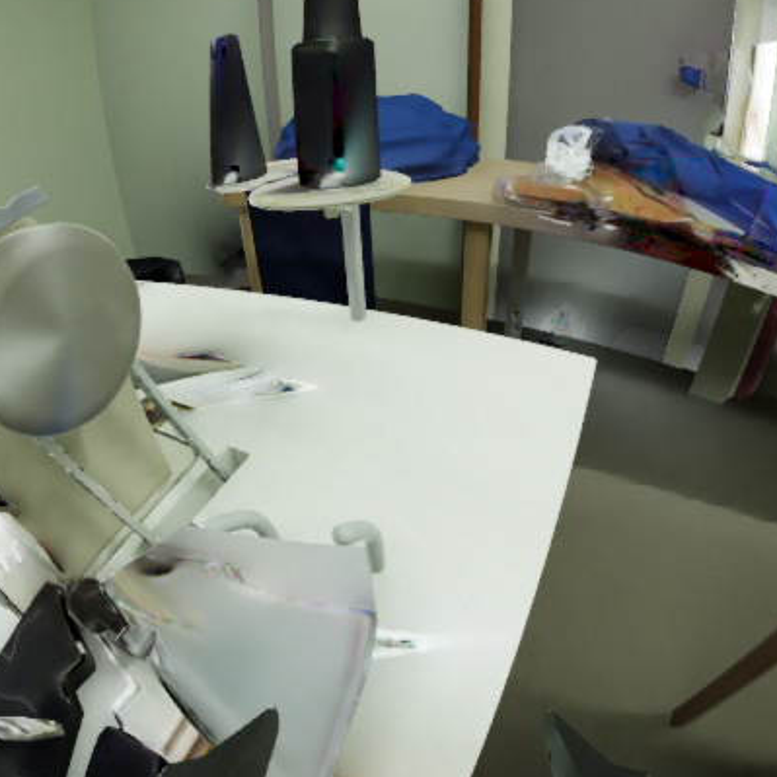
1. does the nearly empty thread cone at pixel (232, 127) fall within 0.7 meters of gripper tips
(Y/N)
Y
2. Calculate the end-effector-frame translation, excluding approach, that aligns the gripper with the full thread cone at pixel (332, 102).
0.052 meters left, then 0.260 meters up
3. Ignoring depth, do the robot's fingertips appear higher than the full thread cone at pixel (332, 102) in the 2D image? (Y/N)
N
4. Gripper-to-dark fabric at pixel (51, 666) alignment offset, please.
0.195 meters left, then 0.058 meters down
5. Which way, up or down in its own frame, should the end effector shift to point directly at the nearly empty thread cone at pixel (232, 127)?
up
